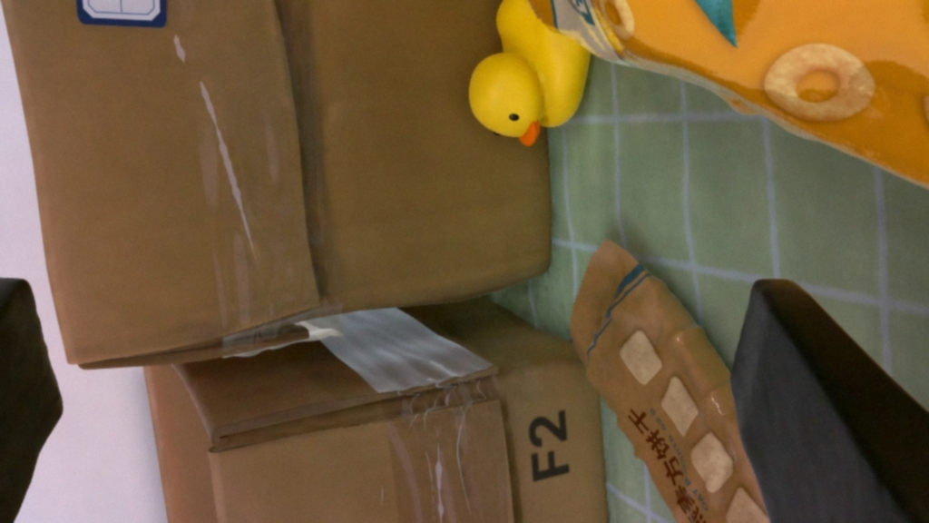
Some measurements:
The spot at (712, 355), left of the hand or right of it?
right
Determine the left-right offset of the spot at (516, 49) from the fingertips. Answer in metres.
right 0.028 m
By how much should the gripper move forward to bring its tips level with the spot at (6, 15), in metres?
0.187 m
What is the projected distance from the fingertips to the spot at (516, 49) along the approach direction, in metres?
0.228 m
